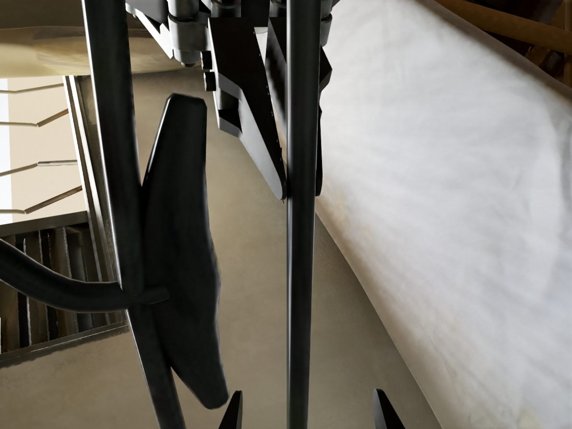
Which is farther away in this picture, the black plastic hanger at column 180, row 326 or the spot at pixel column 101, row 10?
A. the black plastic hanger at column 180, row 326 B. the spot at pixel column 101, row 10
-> A.
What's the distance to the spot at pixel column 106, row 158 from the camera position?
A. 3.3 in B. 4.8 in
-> A.
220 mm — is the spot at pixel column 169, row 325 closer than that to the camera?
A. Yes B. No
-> A.
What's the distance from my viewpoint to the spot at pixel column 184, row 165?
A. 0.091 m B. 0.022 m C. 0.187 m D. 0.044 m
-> A.
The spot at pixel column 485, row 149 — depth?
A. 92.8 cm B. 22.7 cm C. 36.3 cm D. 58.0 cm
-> C.
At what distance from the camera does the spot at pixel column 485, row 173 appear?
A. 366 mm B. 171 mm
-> A.
